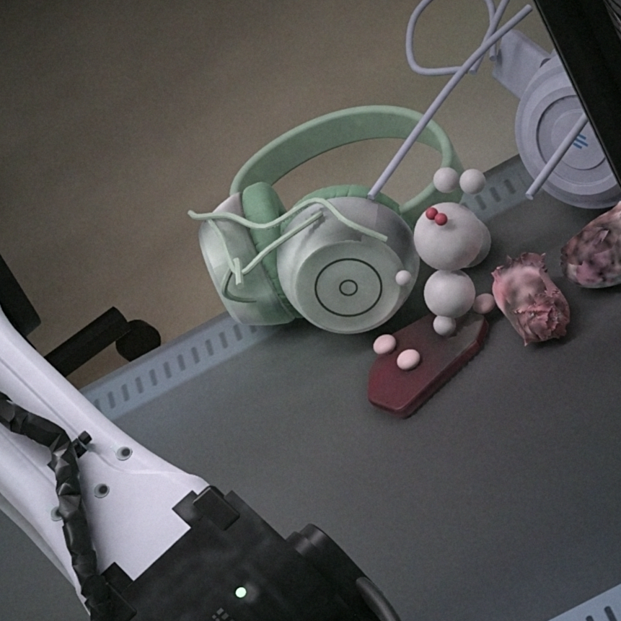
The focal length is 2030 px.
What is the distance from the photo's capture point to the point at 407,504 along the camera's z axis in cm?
120.2

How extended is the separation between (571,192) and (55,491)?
605 mm

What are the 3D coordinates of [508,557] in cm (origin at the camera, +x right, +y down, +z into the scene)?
(11.2, 13.9, 114.0)

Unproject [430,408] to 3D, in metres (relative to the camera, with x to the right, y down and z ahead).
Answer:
(0.074, 0.061, 1.251)

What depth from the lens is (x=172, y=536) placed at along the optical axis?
28.83 inches

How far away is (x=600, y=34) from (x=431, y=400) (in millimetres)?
286

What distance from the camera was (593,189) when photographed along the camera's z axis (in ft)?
4.145

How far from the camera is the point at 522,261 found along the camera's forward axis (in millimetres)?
1253

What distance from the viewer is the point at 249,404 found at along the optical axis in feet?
4.358

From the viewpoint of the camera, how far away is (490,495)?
1.178 metres

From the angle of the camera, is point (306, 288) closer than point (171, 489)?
No

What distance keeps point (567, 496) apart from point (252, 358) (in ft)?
0.941

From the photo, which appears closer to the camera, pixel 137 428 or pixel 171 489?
pixel 171 489

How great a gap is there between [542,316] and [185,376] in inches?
10.80

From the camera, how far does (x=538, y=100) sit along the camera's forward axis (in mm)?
1261

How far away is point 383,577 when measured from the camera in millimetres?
1171

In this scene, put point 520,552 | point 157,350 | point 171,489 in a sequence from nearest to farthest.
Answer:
point 171,489, point 520,552, point 157,350
